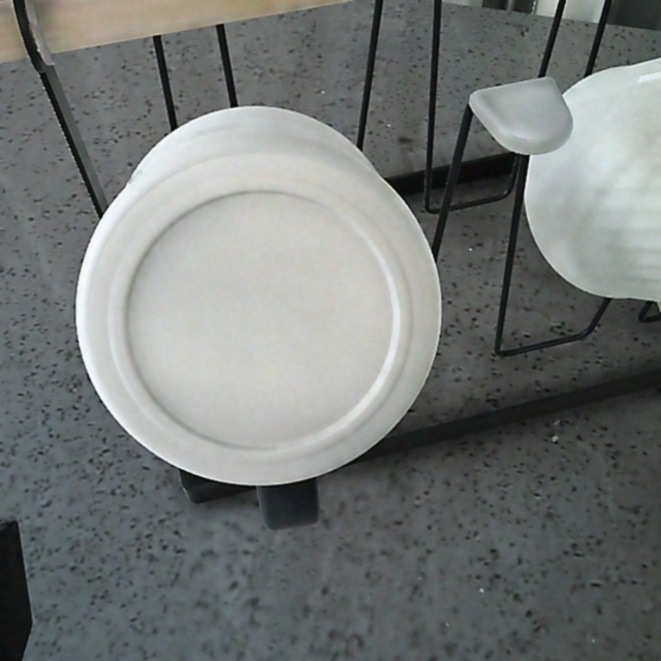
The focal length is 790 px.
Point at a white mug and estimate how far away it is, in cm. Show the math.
Location: (325, 326)
Edges: (156, 454), (365, 156)
Size in pixels = √((365 − 156)² + (454 − 156)²) = 364 px
Real size ≈ 8.6 cm
Depth = focal length × real size ÷ size in pixels = 790 × 8.6 ÷ 364 = 18.7 cm
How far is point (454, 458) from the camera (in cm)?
31.5
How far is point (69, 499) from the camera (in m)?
0.307
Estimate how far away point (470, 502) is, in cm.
30.5
